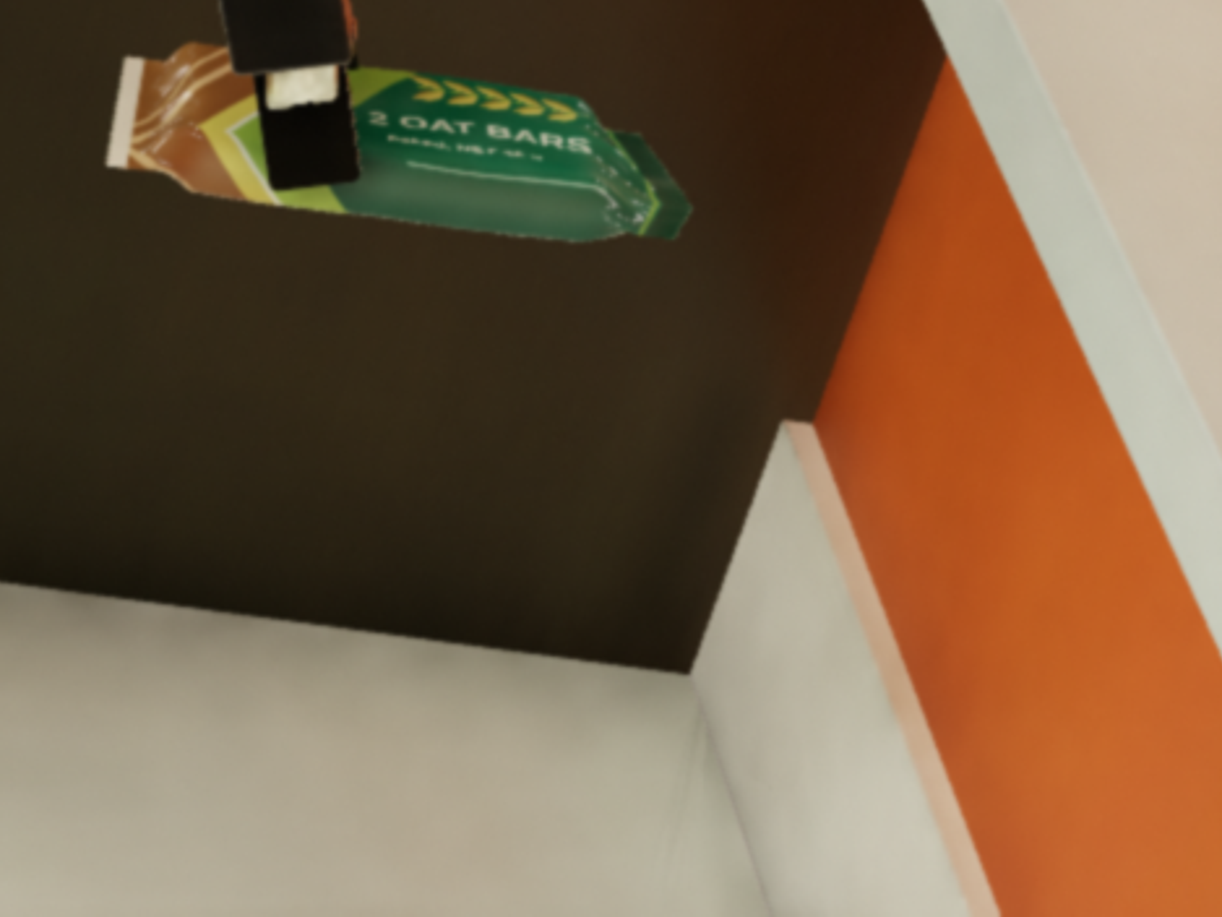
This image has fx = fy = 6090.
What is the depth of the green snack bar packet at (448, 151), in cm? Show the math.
Physical size: about 13.2 cm
Opposite edges: (114, 107), (677, 182)
Size in the image = sqrt((677 - 114)^2 + (182 - 107)^2) = 568 px
Distance = focal length * physical size / size in the image = 6090 * 13.2 / 568 = 141.5 cm
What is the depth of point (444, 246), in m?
1.94
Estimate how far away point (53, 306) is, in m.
1.92
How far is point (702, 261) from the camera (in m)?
1.96
